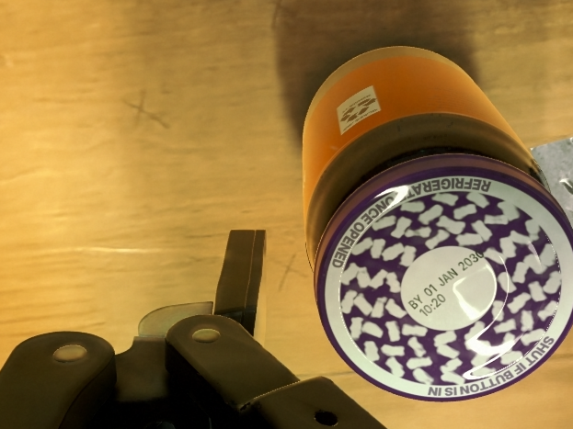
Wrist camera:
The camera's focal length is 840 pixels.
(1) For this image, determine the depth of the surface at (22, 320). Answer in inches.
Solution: About 14.3 inches
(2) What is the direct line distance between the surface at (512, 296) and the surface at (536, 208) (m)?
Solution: About 0.024 metres
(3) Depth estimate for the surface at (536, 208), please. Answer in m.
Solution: About 0.198 metres
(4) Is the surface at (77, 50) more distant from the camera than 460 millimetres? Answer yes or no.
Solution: No
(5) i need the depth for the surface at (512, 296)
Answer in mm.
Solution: About 209 millimetres
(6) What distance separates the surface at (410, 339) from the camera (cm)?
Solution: About 21.4 centimetres
